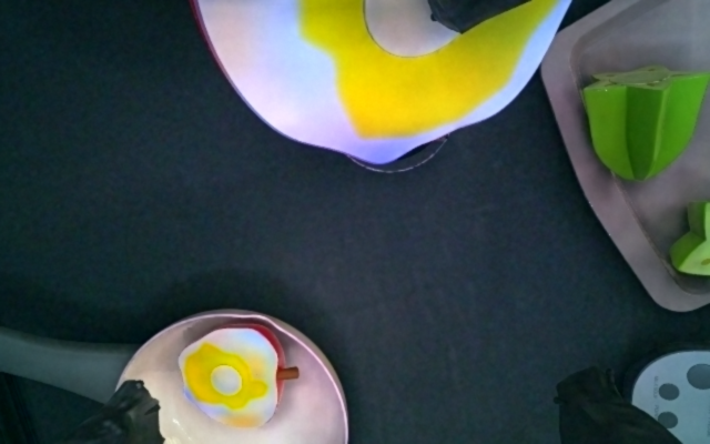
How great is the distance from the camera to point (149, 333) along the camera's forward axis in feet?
1.15

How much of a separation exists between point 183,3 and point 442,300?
191mm

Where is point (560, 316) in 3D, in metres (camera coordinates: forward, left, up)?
(0.337, -0.104, -0.048)

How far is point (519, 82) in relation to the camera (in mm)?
96

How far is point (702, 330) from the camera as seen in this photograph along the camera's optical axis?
33.5 centimetres

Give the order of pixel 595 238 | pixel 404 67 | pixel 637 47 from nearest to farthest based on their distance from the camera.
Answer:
pixel 404 67 < pixel 637 47 < pixel 595 238

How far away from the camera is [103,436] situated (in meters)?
0.09

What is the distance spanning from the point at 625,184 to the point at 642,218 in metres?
0.02

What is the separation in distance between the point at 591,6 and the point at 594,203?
0.297 feet

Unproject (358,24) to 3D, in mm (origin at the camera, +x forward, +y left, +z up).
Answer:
(77, 0, 23)

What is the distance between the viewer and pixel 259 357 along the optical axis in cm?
31.8

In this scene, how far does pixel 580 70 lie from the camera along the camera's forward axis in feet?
1.01

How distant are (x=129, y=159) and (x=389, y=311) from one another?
0.15 meters

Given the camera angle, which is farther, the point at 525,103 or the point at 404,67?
the point at 525,103

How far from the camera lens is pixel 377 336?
1.132ft

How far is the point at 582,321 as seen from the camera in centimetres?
33.7

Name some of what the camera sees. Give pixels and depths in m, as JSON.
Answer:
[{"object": "green toy vegetable", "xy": [645, 107], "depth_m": 0.272}, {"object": "toy food", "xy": [247, 354], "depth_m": 0.319}]

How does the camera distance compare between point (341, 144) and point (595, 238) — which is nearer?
point (341, 144)
